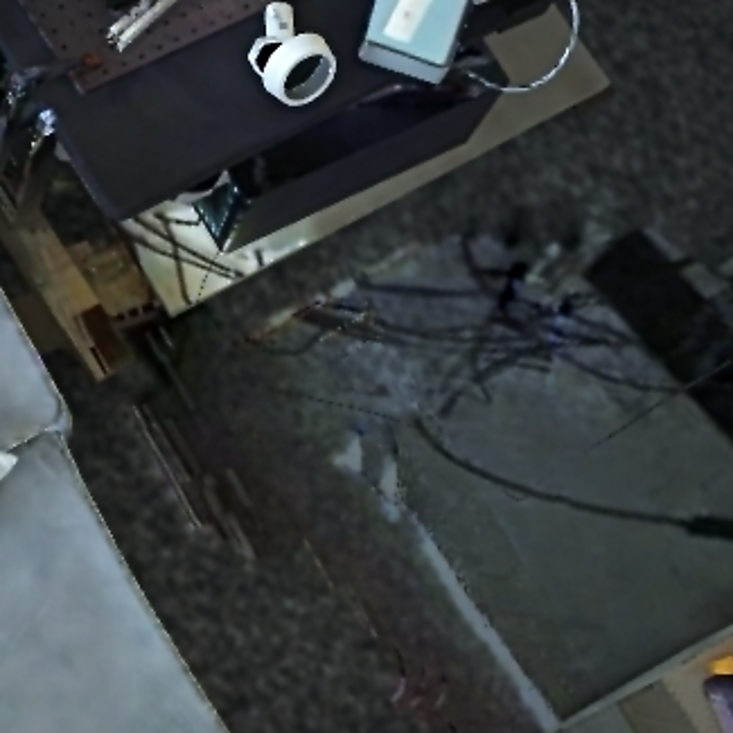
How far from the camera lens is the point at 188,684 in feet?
8.02

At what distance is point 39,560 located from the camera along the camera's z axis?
2443mm

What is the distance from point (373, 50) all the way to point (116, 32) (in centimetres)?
31.9

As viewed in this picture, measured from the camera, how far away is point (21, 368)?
2.54 m

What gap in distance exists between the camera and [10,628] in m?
2.41

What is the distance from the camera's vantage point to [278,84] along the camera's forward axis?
7.659 ft

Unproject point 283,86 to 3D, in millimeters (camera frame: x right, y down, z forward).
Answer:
(-100, -335, 2340)

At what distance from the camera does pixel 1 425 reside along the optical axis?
98.89 inches

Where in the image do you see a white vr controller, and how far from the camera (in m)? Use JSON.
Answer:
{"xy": [280, 59], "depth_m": 2.326}

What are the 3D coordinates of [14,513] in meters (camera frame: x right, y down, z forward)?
(-0.442, 0.184, 2.462)

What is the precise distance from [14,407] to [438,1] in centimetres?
75.0

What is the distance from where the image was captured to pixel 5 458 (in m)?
2.40

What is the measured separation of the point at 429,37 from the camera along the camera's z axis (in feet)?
7.97
